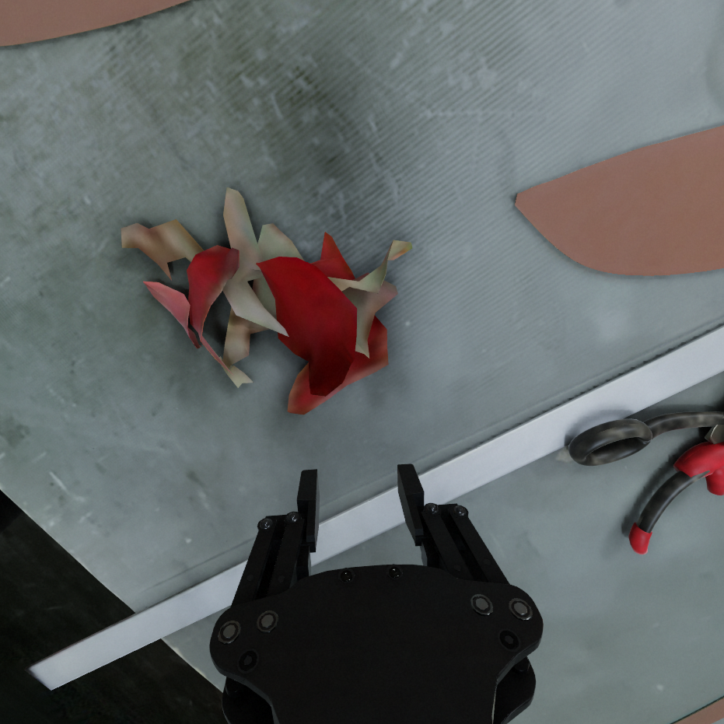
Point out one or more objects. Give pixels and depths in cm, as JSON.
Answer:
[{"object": "long white ruler", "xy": [722, 347], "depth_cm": 22.1}, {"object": "leather offcut", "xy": [323, 313], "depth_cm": 17.8}]

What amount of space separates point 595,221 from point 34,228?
28.0 centimetres

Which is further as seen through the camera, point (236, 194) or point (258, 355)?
point (258, 355)

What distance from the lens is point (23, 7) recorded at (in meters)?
0.135

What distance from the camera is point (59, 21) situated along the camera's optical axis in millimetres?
138

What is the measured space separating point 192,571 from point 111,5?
1.026ft

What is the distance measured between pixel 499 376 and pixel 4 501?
0.405 meters

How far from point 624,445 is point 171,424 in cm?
26.5

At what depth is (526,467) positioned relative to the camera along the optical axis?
24.7 centimetres

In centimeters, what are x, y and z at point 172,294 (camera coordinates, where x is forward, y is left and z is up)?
(18.2, 9.7, 3.6)

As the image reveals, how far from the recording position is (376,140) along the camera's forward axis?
0.168 m

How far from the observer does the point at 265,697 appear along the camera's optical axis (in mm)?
96

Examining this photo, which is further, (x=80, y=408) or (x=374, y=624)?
(x=80, y=408)

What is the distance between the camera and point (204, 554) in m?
0.253

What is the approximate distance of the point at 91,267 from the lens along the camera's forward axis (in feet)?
0.587

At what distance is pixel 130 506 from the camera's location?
23.5cm

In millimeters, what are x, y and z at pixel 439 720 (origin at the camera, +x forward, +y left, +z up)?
(91, -16, -77)

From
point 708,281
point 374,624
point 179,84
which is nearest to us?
point 374,624
